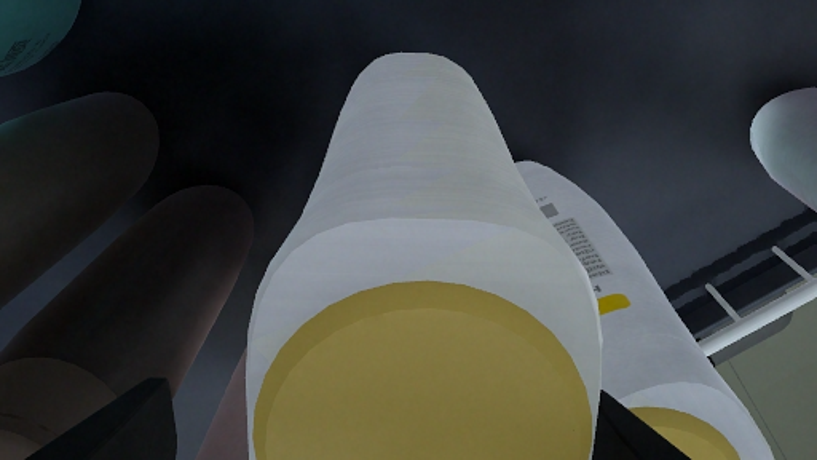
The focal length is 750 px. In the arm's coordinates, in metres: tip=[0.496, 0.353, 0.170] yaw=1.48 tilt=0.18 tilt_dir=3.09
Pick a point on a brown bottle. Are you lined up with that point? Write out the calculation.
Brown bottle: at (128, 321)
Spot straight below the gripper: (392, 141)
Error right in the image: about -0.063 m
Error up in the image: about -0.020 m
Image right, in the arm's axes = (cos(yaw), sin(yaw)) = (cos(1.48), sin(1.48)) = (0.091, 0.996)
Image up, in the arm's axes = (-sin(yaw), cos(yaw)) = (-0.996, 0.091)
Move = error right * image right + error up * image up = -0.063 * (0.091, 0.996) + (-0.020) * (-0.996, 0.091) = (0.014, -0.065) m
New position = tip + move = (0.496, 0.353) + (0.014, -0.065) = (0.510, 0.288) m
Length of the move = sqrt(0.014^2 + (-0.065)^2) = 0.066 m
Lined up (within 0.02 m)? 0.066 >= 0.02, so no
